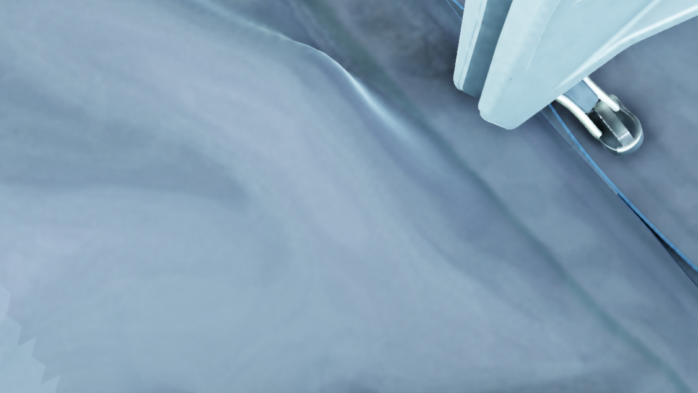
Depth reading at the spot at column 527, row 304?
A) 34.4 centimeters
B) 10.4 centimeters
C) 5.7 centimeters
D) 18.9 centimeters
A
Using depth, how far is the spot at column 346, row 216 from the spot at column 532, row 367?
A) 9.0 centimeters
B) 4.4 centimeters
C) 1.0 centimeters
D) 2.1 centimeters
B
Find out if the spot at column 70, row 367 is farther than 20 centimeters from the camera
A) No
B) Yes
B
Taking 22 centimeters as the threshold, is the spot at column 510, row 34 beyond it from the camera?
A) Yes
B) No
A
I'd like the distance from the camera to the spot at column 346, row 216.
A) 8.5 centimeters
B) 71.9 centimeters
C) 35.3 centimeters
D) 17.3 centimeters
C
What depth does the camera see the spot at column 186, row 93 at?
A) 79.9 centimeters
B) 17.1 centimeters
C) 7.9 centimeters
D) 36.9 centimeters
D
